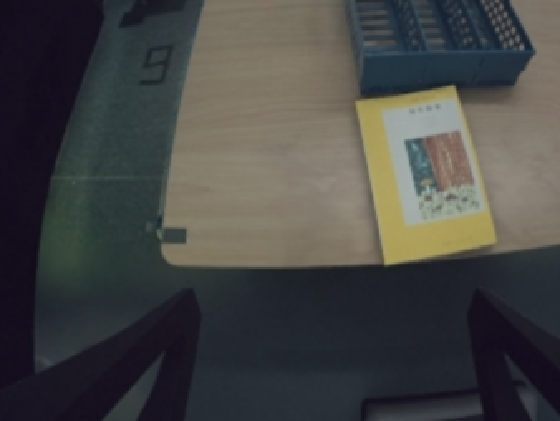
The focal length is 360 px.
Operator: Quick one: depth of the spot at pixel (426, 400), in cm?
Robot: 81.9 centimetres.
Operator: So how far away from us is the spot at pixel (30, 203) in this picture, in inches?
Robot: 45.7 inches.
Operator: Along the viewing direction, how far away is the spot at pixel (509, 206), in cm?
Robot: 40.8 centimetres.
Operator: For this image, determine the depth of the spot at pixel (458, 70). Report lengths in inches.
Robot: 16.4 inches.
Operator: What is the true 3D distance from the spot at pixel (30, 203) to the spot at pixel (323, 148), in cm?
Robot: 123.7 centimetres.
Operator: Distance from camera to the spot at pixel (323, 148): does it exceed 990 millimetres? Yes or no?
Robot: No.
